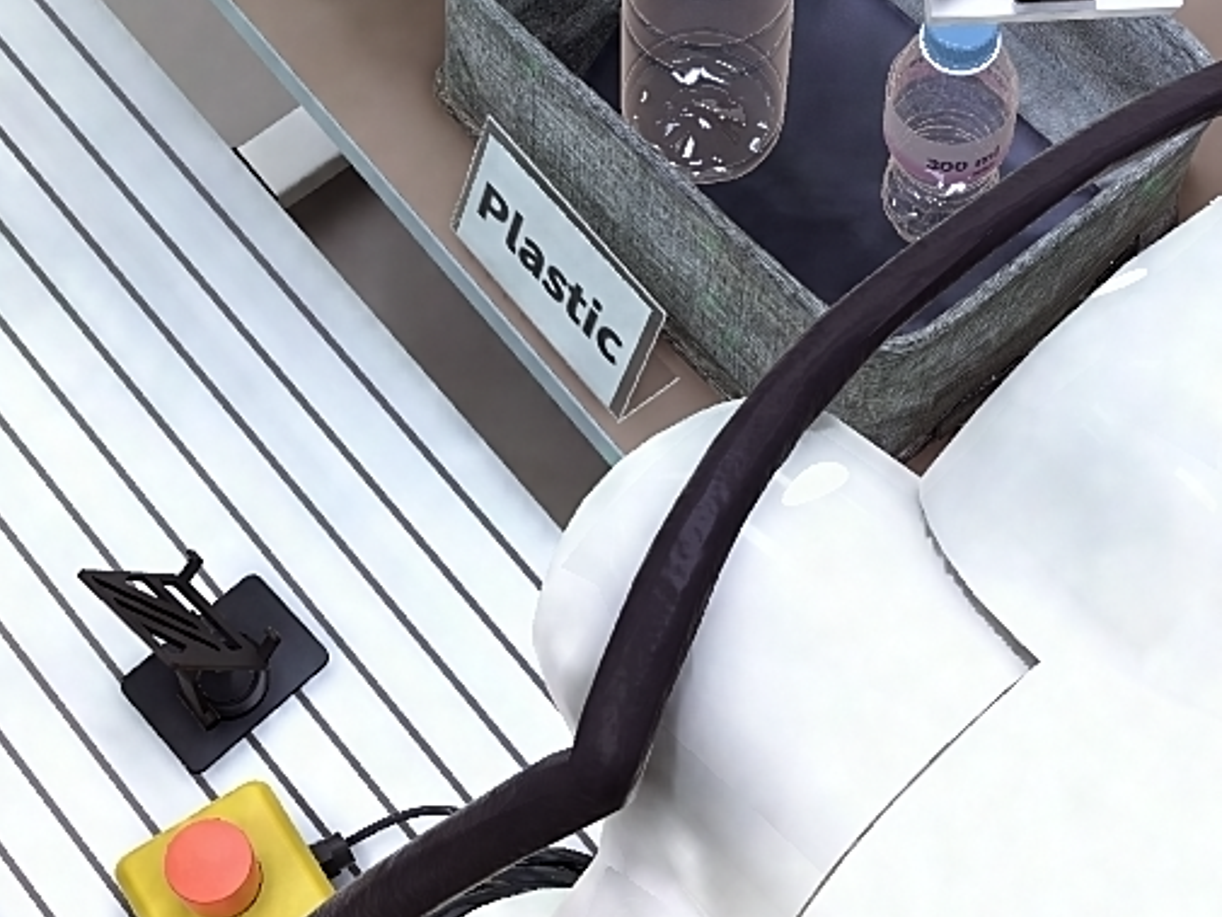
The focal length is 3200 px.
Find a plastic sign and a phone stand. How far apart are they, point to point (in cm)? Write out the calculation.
Plastic sign: at (557, 293), depth ≈ 138.2 cm
Phone stand: at (238, 635), depth ≈ 143.8 cm
Difference across the image ≈ 21.0 cm
Depth difference = 143.8 − 138.2 = 5.6 cm
Total distance = √(difference across the image² + depth difference²) = √(21.0² + 5.6²) = 21.7 cm
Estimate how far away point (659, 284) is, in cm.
138.5
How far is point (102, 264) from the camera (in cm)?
159.5
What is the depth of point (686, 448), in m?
0.756
